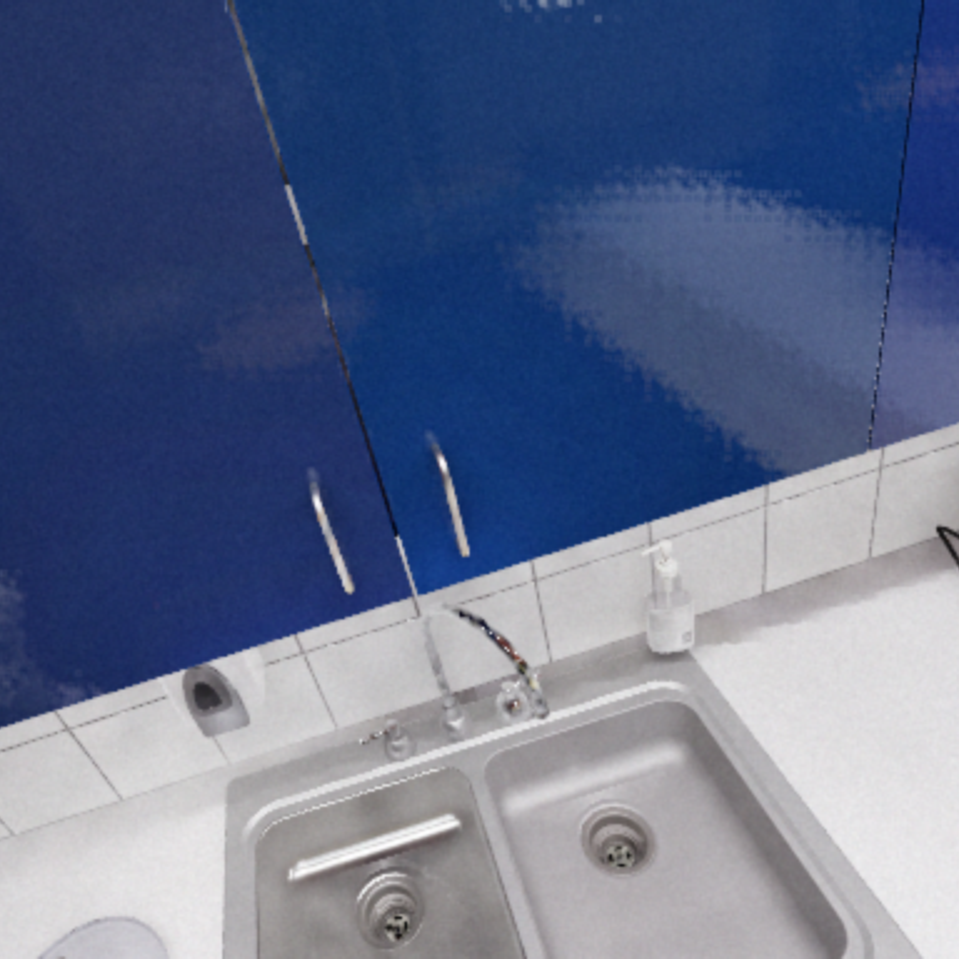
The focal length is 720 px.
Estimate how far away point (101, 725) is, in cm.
119.1
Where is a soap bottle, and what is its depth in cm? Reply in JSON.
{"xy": [675, 628], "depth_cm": 120.8}
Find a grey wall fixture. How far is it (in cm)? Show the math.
Pixel: (231, 715)
Edge pixels: (190, 711), (234, 688)
Apparent size = √((234 − 190)² + (711 − 688)²) = 50 px
Physical size ≈ 7.3 cm
Depth = focal length × physical size / apparent size = 720 × 7.3 / 50 = 105.1 cm
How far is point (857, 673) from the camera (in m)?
1.13
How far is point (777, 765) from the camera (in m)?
1.04
